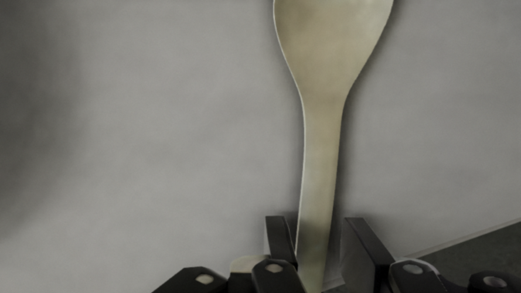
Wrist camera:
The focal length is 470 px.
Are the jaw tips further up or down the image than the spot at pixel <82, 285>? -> up
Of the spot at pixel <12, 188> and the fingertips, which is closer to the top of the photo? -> the spot at pixel <12, 188>
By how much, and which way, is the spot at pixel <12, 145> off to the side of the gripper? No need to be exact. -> left: 11 centimetres
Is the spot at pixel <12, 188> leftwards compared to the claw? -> yes
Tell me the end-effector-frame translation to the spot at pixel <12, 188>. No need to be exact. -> left: 11 centimetres / up: 2 centimetres / forward: 1 centimetre
